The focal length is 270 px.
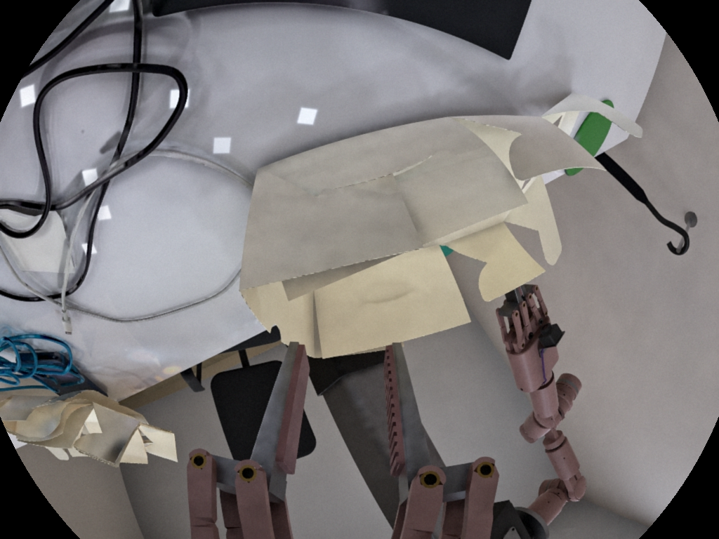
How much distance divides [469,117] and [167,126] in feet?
0.56

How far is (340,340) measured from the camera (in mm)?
209

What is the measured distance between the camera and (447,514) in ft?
0.22

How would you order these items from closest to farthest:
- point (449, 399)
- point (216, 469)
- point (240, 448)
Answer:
point (216, 469) < point (240, 448) < point (449, 399)

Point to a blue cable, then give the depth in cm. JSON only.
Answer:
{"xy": [80, 381], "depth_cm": 16.7}

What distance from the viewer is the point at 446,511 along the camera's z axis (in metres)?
0.07

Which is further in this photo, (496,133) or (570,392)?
(570,392)

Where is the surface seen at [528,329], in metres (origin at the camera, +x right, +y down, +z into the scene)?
(0.216, 0.077, 0.290)

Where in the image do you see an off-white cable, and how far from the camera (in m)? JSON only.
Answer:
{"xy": [65, 317], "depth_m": 0.113}

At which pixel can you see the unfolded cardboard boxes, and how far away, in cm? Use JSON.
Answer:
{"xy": [131, 455], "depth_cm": 26.3}

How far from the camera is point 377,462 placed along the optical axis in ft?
1.30

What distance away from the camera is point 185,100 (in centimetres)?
7.5

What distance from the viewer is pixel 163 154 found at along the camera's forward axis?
9.8 cm

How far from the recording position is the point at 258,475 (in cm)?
6.1

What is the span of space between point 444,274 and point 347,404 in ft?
1.17

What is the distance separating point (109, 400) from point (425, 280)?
44.8 cm

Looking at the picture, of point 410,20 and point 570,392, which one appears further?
point 570,392

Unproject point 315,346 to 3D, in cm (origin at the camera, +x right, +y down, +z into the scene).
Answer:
(-3.6, 6.4, 21.3)

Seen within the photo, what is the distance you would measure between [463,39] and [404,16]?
0.154 feet

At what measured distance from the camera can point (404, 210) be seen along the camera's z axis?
0.11 m

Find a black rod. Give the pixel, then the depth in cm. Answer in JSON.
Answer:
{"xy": [604, 161], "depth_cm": 37.0}

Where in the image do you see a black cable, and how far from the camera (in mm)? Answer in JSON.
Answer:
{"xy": [133, 67], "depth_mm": 53}

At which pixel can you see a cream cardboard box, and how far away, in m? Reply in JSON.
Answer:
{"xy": [328, 255], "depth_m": 0.101}
